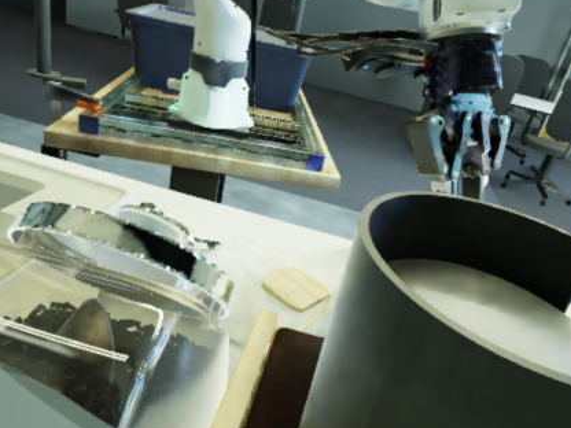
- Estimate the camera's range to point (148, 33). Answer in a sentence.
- The camera sees point (148, 33) at a depth of 123.1 centimeters.
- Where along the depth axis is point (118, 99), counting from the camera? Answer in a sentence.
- Relative to the camera, point (118, 99) sits at a depth of 104.6 centimeters.
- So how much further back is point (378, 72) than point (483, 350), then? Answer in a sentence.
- Seen from the camera, point (378, 72) lies further off than point (483, 350) by about 41.4 centimeters.
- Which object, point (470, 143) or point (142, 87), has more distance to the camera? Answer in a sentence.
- Of point (470, 143) and point (142, 87), the more remote from the camera is point (142, 87).
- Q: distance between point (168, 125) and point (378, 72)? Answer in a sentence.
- The direct distance between point (168, 125) and point (378, 72) works out to 58.4 centimeters.
